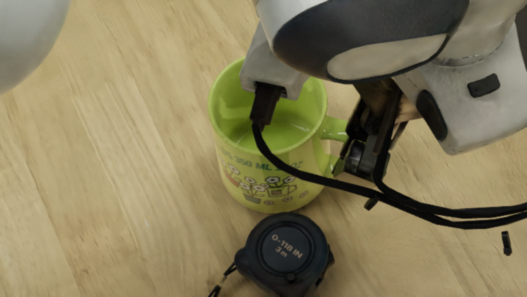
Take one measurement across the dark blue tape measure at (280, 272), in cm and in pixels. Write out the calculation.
Physical span ≈ 6.1 cm
Edge pixels: (243, 246), (312, 294)
Span in pixels = √((312 − 243)² + (294 − 246)²) = 84 px
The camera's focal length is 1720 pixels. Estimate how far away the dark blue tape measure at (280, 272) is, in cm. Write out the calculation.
Depth = focal length × physical span ÷ span in pixels = 1720 × 6.1 ÷ 84 = 124.9 cm
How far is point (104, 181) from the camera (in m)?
1.308
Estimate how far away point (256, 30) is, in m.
1.065
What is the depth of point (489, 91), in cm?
103.6
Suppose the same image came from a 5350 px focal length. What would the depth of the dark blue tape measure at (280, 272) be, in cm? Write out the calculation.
Depth = focal length × physical span ÷ span in pixels = 5350 × 6.1 ÷ 84 = 388.5 cm
